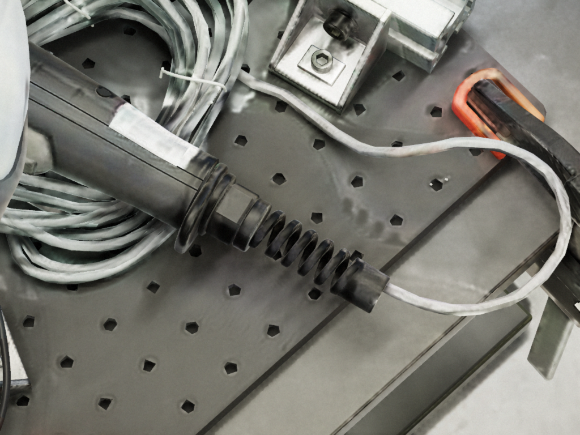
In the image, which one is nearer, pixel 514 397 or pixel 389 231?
pixel 389 231

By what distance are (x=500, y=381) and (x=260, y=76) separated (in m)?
0.749

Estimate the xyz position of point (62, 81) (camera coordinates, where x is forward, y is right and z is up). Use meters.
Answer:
(0.846, -0.098, 0.058)

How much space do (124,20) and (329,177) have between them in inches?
4.81

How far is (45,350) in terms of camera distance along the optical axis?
33.71 inches

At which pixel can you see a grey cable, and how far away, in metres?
(197,95), 0.883 metres

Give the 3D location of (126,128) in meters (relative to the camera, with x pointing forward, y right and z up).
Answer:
(0.844, -0.070, 0.038)

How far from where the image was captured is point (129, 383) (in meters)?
0.852

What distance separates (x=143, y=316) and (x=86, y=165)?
73 millimetres

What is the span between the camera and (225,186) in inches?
33.14

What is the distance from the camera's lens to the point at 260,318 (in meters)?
0.864

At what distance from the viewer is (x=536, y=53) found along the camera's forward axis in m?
0.925

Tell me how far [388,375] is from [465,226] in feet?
0.259

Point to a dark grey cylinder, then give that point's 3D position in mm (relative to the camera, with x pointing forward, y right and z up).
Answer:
[139,175], at (840, -64, 18)

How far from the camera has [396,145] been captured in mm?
898

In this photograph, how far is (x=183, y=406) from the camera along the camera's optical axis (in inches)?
33.60

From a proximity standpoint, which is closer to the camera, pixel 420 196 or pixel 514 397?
pixel 420 196

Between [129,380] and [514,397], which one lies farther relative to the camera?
[514,397]

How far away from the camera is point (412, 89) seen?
0.903 metres
